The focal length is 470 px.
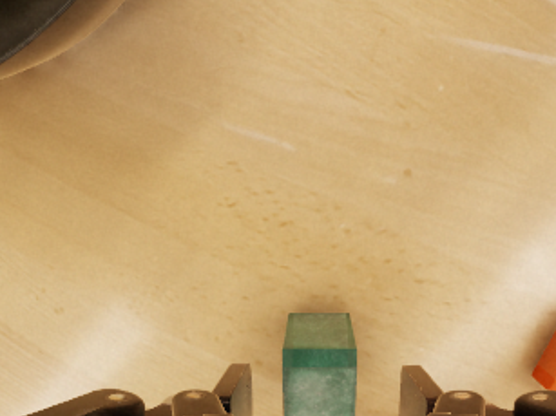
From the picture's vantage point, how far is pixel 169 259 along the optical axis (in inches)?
7.94

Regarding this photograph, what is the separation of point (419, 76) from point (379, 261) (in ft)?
0.261

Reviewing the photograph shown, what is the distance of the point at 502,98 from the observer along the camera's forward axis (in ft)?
0.598

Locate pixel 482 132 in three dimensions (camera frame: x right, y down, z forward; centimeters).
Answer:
(8.7, -3.2, 18.5)

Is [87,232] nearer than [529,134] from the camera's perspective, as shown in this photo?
No

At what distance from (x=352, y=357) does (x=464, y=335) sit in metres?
0.068

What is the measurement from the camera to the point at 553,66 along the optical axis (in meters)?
0.178

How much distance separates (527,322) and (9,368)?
0.865 ft

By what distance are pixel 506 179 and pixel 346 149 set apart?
0.233ft

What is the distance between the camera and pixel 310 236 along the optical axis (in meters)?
0.196

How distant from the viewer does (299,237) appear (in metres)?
0.196

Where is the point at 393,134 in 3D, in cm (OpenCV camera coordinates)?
(4.8, -3.0, 18.8)

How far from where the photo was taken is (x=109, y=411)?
93 mm

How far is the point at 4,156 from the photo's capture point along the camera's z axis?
0.204m

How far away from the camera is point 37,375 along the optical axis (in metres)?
0.216
